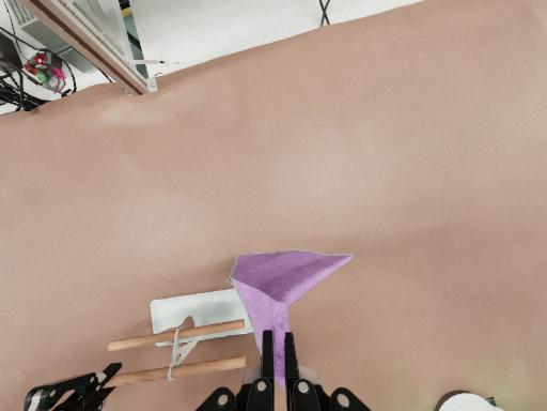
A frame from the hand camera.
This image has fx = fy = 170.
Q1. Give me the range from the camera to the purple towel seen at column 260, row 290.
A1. roughly 16.4 cm

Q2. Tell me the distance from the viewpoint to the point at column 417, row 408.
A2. roughly 40.0 cm

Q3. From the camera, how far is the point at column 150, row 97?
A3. roughly 40.2 cm

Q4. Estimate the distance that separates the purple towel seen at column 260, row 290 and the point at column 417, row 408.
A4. roughly 59.1 cm

